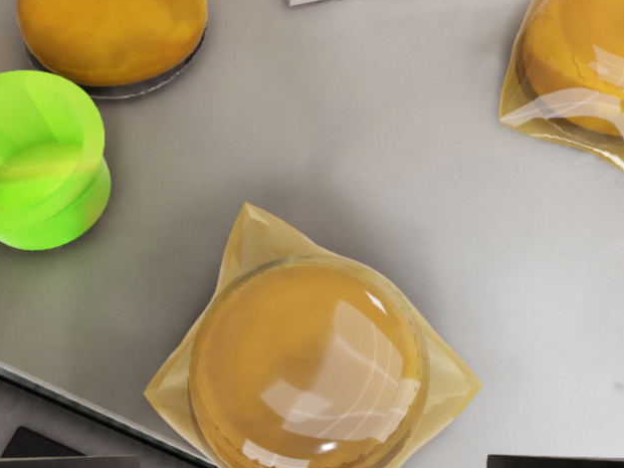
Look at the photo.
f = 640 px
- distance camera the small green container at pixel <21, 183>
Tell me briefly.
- 10.9 inches or so.
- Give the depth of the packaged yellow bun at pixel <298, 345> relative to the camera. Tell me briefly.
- Estimated at 8.2 inches.
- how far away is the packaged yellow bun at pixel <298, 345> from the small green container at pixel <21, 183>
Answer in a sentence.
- I'd say 5.9 inches.
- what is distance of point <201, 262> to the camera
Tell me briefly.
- 10.4 inches from the camera.
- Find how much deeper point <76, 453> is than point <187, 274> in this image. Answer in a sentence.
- That's about 20.6 inches.
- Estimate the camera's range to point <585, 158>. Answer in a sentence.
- The camera is 11.0 inches from point <585, 158>.
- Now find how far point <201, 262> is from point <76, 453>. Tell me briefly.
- Straight line: 24.8 inches.
